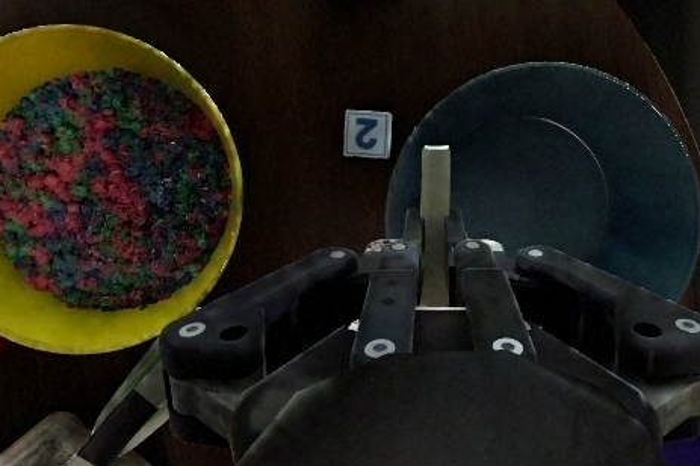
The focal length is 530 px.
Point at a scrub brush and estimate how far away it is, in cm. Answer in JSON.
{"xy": [132, 427], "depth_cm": 29.1}
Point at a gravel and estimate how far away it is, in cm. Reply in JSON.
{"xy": [180, 130], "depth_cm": 31.1}
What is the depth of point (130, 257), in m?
0.308
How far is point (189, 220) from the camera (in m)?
0.308
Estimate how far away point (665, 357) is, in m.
0.114
